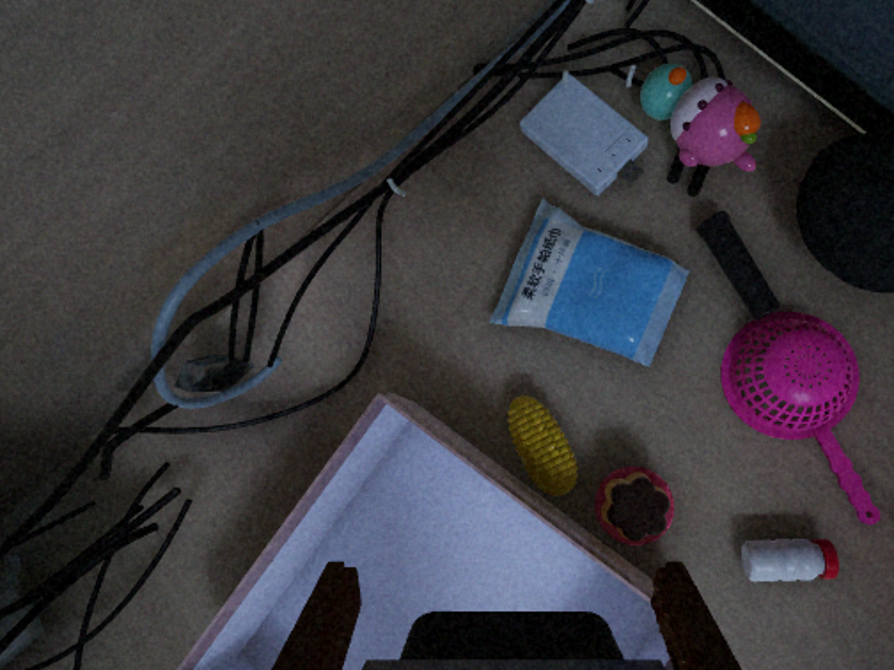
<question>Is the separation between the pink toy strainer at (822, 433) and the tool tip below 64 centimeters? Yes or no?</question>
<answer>Yes</answer>
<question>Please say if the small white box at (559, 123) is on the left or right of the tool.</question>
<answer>Right</answer>
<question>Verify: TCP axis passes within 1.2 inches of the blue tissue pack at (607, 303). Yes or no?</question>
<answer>No</answer>
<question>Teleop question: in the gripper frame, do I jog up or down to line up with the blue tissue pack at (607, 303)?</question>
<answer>Up</answer>
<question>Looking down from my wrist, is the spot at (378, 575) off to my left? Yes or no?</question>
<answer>Yes</answer>
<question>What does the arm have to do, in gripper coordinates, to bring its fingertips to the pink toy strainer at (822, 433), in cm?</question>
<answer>Right: 18.3 centimeters, down: 5.3 centimeters and forward: 17.7 centimeters</answer>
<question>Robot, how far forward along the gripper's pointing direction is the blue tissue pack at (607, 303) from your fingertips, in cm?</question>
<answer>Roughly 21.0 centimeters</answer>
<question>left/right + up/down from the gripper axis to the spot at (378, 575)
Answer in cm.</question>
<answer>Left: 7.7 centimeters and down: 14.7 centimeters</answer>
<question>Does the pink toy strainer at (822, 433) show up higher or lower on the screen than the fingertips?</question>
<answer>Higher</answer>
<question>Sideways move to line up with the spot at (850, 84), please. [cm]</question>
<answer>Right: 19.4 centimeters</answer>
